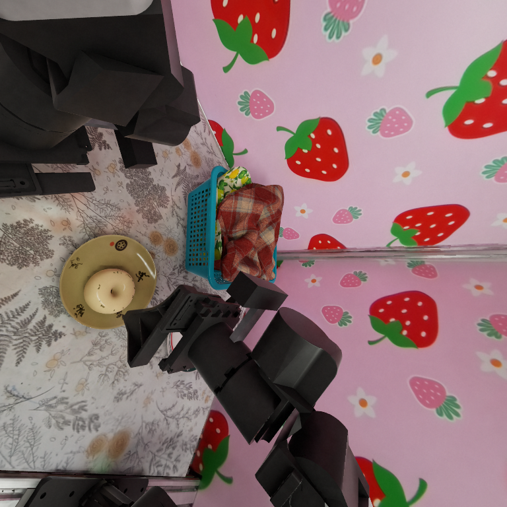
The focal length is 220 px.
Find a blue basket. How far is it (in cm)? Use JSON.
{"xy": [210, 273], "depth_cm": 43.5}
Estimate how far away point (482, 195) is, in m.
0.570
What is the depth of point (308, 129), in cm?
57.8
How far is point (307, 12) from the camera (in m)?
0.427
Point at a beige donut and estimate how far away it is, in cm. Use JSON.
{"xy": [109, 302], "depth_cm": 32.9}
